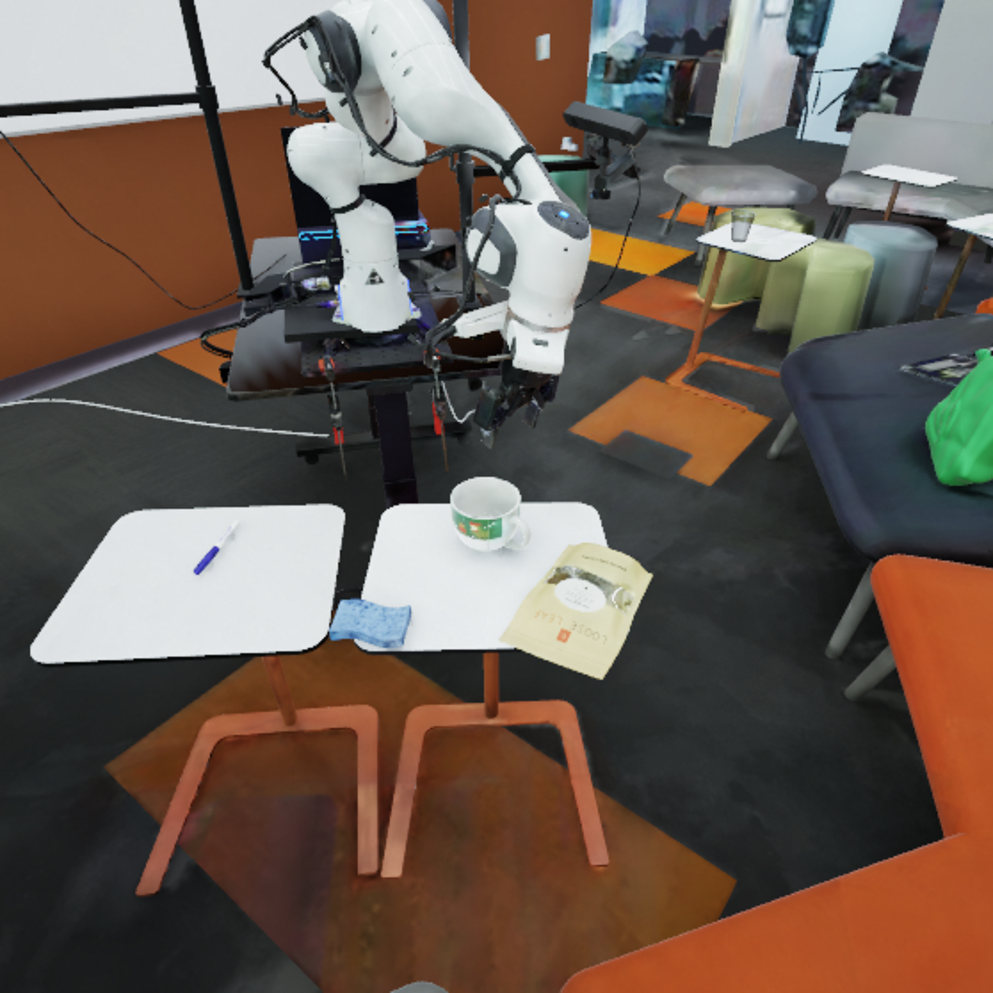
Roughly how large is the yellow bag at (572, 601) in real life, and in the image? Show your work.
True size ≈ 16.5 cm
Opposite edges: (534, 585), (629, 626)
Size in pixels = √((629 − 534)² + (626 − 585)²) = 103 px
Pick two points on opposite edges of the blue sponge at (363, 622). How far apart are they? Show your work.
True size ≈ 11.0 cm
Opposite edges: (334, 619), (407, 627)
Size in pixels = √((407 − 334)² + (627 − 619)²) = 73 px
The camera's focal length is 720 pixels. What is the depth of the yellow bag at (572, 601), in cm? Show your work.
Depth = focal length × true size / size in pixels = 720 × 16.5 / 103 = 115.3 cm
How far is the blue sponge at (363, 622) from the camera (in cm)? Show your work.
Depth = focal length × true size / size in pixels = 720 × 11.0 / 73 = 108.5 cm
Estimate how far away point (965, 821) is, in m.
1.062
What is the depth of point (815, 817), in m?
1.525
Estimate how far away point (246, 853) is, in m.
1.423
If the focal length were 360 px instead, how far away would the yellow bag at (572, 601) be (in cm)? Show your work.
Depth = focal length × true size / size in pixels = 360 × 16.5 / 103 = 57.7 cm
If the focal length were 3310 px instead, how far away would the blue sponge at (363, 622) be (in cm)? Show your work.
Depth = focal length × true size / size in pixels = 3310 × 11.0 / 73 = 498.8 cm
